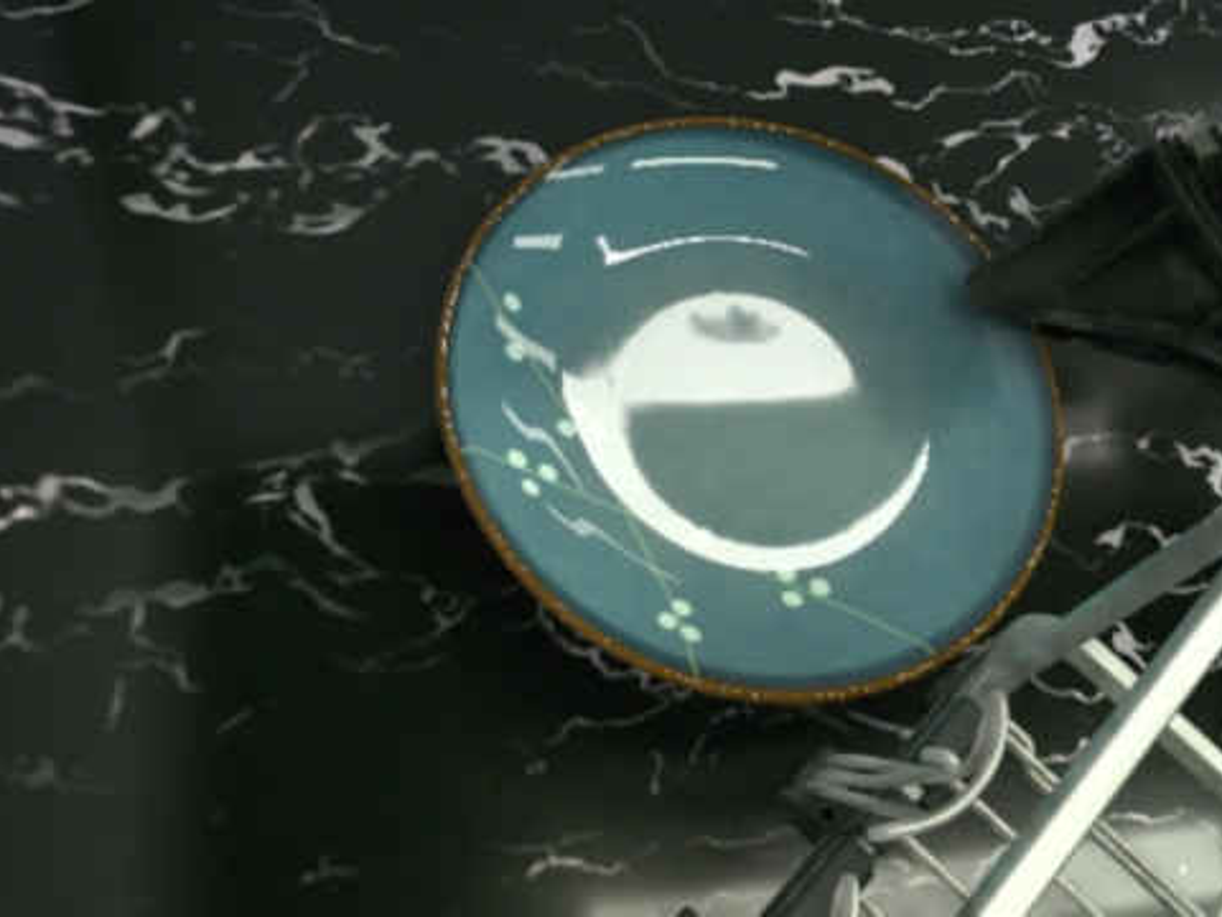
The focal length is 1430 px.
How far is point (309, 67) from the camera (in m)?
0.539
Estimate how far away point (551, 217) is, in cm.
48.5
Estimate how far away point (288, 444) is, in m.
0.475
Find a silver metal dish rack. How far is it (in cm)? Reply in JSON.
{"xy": [836, 808], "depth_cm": 40.0}
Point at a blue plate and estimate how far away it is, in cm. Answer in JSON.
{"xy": [653, 327], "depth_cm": 49.6}
